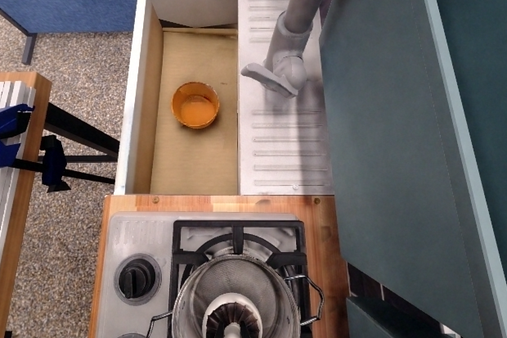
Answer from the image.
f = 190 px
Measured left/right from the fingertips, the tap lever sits 5 cm to the right.
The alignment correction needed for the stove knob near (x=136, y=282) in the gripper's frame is 9 cm to the left and 1 cm up.
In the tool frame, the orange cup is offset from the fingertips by 6 cm to the left, 24 cm up and 18 cm forward.
